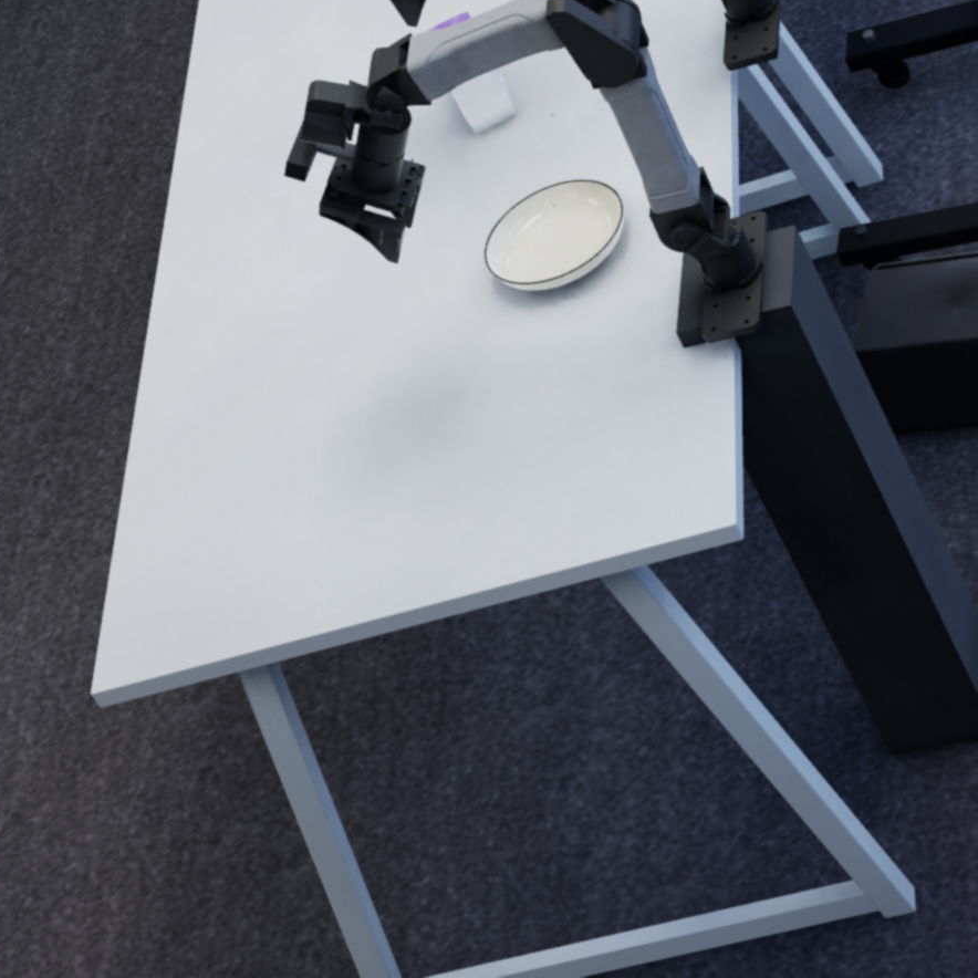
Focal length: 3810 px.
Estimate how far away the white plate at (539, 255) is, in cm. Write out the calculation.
Actual size: about 18.0 cm
Edges: (489, 269), (621, 202)
Apparent size = sqrt((621 - 489)^2 + (269 - 202)^2) = 148 px
Distance = focal length * actual size / apparent size = 3810 * 18.0 / 148 = 463.4 cm
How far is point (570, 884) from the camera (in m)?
4.977
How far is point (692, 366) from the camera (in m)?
4.412
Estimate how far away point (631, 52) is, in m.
4.179
